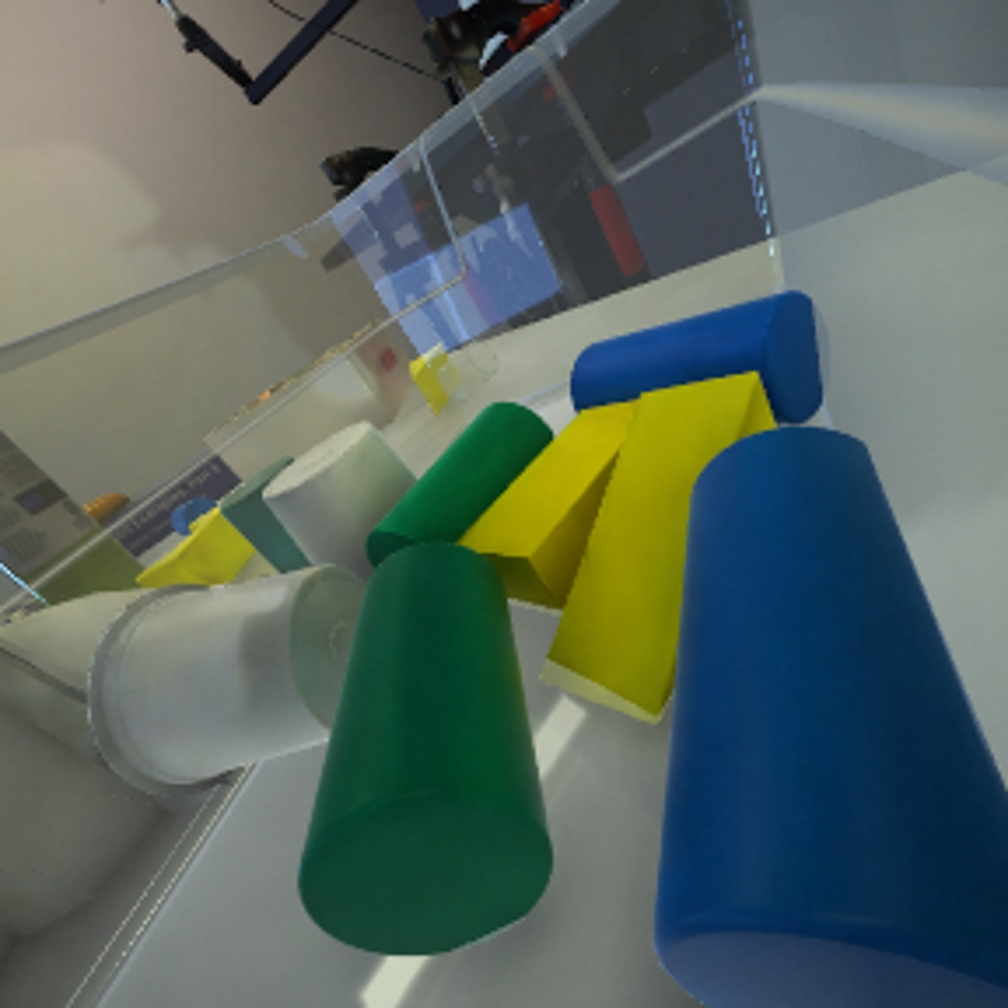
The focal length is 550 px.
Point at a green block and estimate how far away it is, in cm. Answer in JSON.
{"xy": [453, 803], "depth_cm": 6.0}
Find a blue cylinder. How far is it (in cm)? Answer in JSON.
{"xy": [859, 740], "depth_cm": 4.1}
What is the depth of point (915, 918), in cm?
3.2
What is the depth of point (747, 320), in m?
0.118
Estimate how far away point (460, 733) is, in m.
0.068
